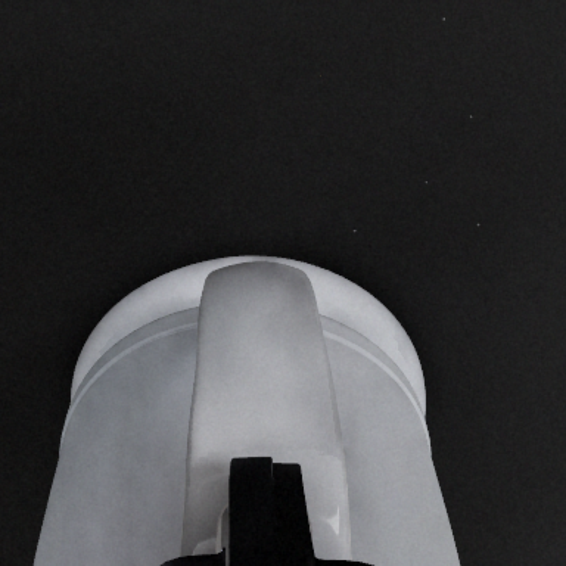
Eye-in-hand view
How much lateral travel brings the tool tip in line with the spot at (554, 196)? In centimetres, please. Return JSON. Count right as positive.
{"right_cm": 10.6}

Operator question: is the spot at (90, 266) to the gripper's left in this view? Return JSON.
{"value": true}

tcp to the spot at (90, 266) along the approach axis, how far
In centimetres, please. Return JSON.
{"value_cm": 17.2}

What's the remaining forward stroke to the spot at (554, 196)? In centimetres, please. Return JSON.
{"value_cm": 16.5}

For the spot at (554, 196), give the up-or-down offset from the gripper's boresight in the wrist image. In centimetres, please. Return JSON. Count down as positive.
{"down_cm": -2.5}

